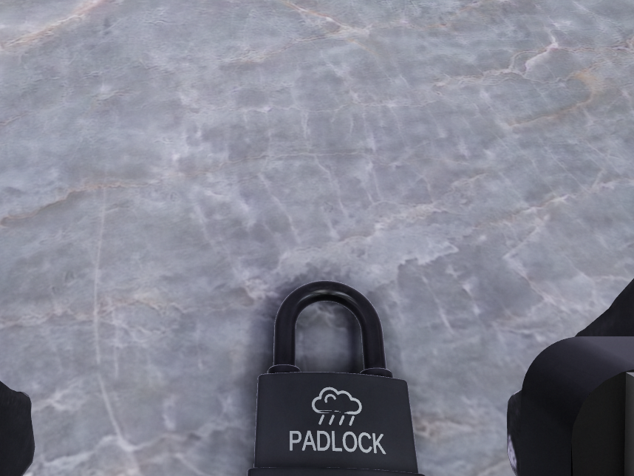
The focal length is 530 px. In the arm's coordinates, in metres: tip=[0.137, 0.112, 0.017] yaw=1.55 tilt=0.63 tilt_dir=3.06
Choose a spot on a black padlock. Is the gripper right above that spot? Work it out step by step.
Black padlock: pixel (321, 417)
Going straight down, the gripper lands at: (260, 453)
Offset right in the picture ~ 0.020 m
Offset up in the picture ~ 0.010 m
Picture right, in the arm's axes = (cos(yaw), sin(yaw)) = (cos(1.55), sin(1.55)) = (0.021, 1.000)
Picture up, in the arm's axes = (-sin(yaw), cos(yaw)) = (-1.000, 0.021)
Move = offset right * picture right + offset up * picture up = 0.020 * (0.021, 1.000) + 0.010 * (-1.000, 0.021) = (-0.010, 0.020) m
Target = tip + move = (0.137, 0.112) + (-0.010, 0.020) = (0.127, 0.132) m
Distance to move = sqrt((-0.010)**2 + 0.020**2) = 0.022 m
Lined up (within 0.02 m)? 0.022 >= 0.02, so no
